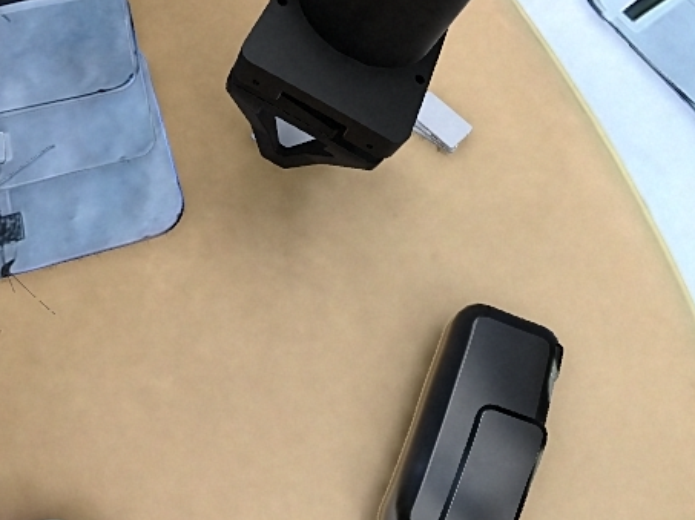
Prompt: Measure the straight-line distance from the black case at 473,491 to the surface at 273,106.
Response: 17.0 centimetres.

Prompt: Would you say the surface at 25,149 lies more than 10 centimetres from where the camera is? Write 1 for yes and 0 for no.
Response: 1

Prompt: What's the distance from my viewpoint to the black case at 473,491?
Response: 24.0 centimetres.

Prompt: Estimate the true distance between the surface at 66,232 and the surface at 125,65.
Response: 10.4 centimetres.

